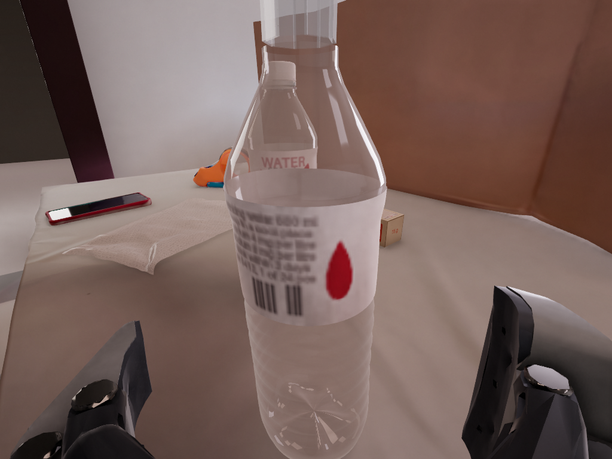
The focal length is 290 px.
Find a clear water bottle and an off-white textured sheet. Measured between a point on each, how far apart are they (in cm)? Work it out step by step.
Clear water bottle: at (327, 260), depth ≈ 10.6 cm
Off-white textured sheet: at (196, 220), depth ≈ 51.5 cm
Gap across the image ≈ 20.4 cm
Depth gap = 51.5 − 10.6 = 40.9 cm
Straight-line distance = √(gap across the image² + depth gap²) = √(20.4² + 40.9²) = 45.7 cm
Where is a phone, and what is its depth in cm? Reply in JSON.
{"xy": [90, 210], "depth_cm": 55.1}
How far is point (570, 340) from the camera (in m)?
0.064
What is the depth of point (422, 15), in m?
0.561
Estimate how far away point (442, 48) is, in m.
0.549
